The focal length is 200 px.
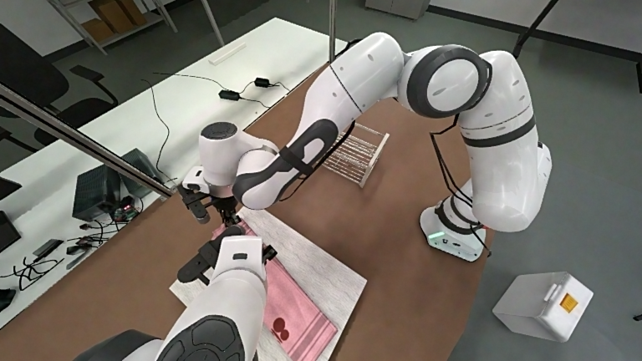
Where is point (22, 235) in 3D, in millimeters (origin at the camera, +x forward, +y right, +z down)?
(785, -1190, 218)

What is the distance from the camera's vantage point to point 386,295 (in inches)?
25.91

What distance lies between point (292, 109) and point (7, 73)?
1.85 metres

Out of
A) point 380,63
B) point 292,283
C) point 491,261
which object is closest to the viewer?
point 380,63

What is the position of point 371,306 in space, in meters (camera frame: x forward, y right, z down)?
(0.644, 0.165, 0.411)

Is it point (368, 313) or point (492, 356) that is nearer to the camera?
point (368, 313)

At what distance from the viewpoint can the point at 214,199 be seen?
0.52 metres

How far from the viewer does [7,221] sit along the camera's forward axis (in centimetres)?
80.2

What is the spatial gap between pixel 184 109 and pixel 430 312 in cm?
148.7

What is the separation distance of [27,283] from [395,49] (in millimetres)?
1354

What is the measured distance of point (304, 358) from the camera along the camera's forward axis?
520mm

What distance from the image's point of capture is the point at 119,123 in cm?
108.1

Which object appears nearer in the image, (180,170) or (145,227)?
(145,227)

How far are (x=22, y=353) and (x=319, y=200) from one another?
40.68 inches

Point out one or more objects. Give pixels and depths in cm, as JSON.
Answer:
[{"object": "rack", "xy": [376, 155], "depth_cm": 72.4}, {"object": "board", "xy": [303, 261], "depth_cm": 64.6}, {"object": "white case", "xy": [556, 307], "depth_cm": 97.2}]

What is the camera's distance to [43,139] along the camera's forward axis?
1361 millimetres

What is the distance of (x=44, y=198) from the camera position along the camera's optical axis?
2.832ft

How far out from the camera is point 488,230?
0.76m
